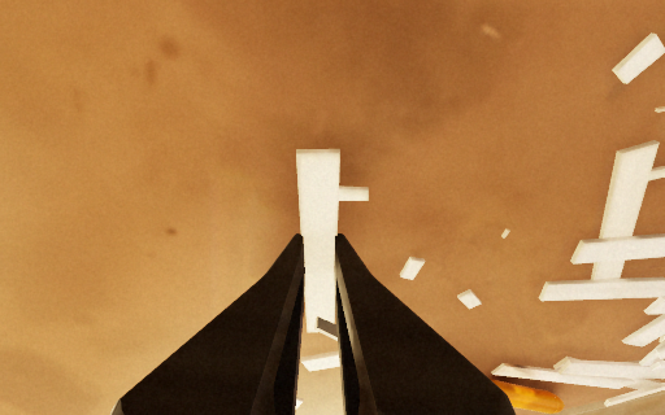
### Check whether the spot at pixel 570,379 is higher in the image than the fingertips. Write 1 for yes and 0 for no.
0

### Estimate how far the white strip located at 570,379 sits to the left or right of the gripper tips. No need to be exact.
15 cm to the right

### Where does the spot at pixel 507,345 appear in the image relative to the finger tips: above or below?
below

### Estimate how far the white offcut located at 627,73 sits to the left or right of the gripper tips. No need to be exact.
10 cm to the right

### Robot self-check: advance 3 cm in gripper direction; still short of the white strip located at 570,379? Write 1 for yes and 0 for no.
0

